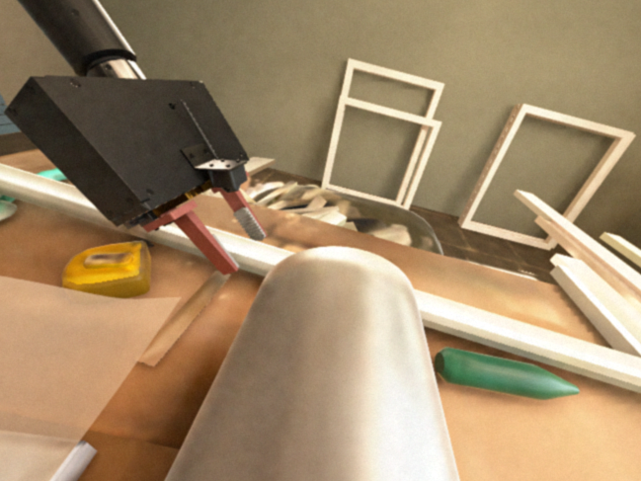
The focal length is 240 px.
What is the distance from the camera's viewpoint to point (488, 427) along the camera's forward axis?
7.55 inches

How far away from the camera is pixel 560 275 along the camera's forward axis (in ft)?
1.190

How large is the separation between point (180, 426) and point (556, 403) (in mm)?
326

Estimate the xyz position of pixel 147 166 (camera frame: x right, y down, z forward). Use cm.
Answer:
(-12.3, -5.4, 18.3)

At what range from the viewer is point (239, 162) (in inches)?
8.77

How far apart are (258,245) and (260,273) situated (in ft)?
0.101

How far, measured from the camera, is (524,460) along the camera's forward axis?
17.6 centimetres

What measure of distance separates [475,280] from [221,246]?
1.158ft

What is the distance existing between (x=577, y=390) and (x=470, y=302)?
0.394ft

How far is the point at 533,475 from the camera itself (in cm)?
17.0

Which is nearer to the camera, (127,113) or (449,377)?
(127,113)

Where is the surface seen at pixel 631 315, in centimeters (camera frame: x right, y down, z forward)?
(44.9, 10.8, 30.5)

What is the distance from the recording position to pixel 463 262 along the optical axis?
1.236 feet

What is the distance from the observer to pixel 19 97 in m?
0.152

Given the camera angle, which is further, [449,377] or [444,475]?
[449,377]

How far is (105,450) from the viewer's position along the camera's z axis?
6.18 inches

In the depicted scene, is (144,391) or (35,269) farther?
(35,269)
